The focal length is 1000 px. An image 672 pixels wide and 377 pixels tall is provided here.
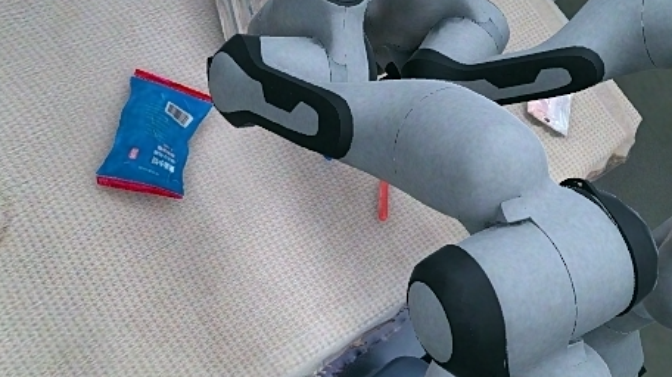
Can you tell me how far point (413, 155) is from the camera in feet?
2.764

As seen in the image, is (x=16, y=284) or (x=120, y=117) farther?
(x=120, y=117)

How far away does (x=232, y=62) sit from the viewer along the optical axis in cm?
103.1

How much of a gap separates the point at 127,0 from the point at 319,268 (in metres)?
0.506

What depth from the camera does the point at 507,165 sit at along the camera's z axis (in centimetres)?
79.1

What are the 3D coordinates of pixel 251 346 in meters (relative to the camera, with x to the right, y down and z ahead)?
(-0.117, 0.219, 1.391)

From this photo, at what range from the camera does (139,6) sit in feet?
5.048

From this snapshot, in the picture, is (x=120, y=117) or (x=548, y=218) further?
(x=120, y=117)

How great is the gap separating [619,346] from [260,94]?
794mm

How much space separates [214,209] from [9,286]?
0.303 metres

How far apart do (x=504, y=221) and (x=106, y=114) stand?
0.805 m

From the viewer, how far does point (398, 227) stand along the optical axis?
1.569 metres

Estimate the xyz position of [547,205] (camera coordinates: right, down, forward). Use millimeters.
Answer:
(173, 14, 810)

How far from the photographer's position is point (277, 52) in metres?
1.042

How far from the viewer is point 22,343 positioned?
1.271m

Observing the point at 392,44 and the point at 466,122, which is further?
the point at 392,44

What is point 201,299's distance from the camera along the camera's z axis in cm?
138.9
